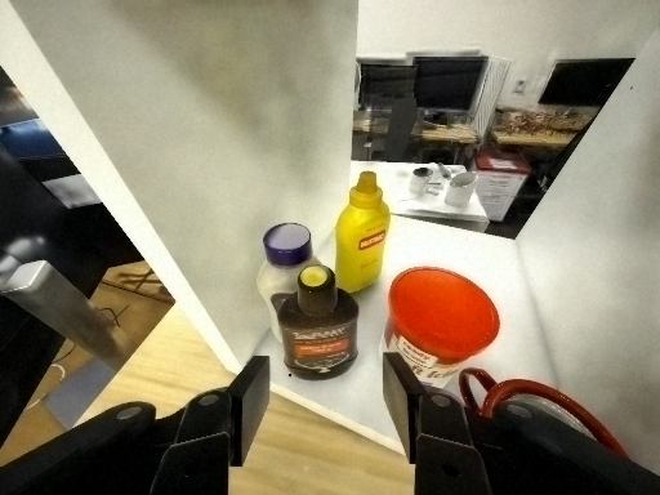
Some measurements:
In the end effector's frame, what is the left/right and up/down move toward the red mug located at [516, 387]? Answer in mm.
153mm to the right and 48mm down
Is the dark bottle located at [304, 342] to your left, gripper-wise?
Yep
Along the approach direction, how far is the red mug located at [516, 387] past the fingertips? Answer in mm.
78mm
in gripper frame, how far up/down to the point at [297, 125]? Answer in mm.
204mm up
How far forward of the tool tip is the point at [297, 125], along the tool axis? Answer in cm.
12.9cm
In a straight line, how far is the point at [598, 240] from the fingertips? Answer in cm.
33.2cm
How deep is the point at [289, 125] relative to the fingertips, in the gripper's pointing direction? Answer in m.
0.115m
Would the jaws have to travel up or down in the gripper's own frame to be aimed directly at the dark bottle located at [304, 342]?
Down
